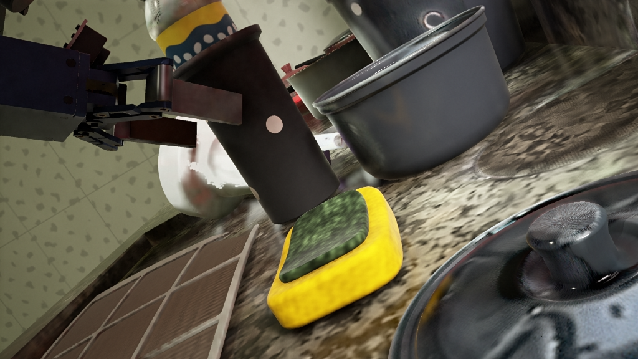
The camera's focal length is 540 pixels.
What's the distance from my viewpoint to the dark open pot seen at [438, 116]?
338 mm
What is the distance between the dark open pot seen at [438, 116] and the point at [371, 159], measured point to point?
59 mm
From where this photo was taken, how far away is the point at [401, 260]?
245 mm
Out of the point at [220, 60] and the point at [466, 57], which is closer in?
The point at [466, 57]
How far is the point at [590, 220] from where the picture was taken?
145 mm
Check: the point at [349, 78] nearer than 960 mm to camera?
Yes
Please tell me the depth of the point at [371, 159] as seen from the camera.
374 mm
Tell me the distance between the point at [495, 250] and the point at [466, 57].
181 mm
